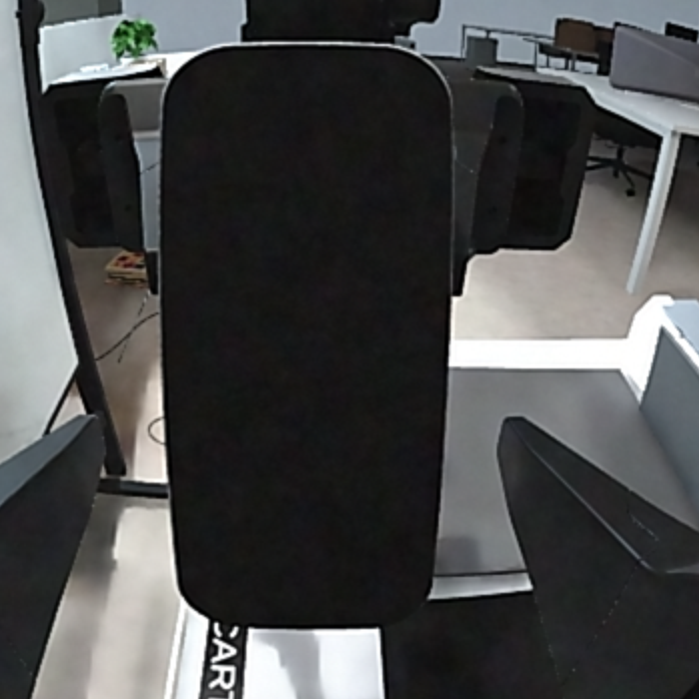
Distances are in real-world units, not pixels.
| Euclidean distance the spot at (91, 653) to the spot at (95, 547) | 273 millimetres |
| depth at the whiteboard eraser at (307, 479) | 108 millimetres |
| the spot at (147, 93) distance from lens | 144 millimetres |
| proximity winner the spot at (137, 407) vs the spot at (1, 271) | The spot at (1, 271) |
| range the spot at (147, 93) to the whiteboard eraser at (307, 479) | 119 millimetres |
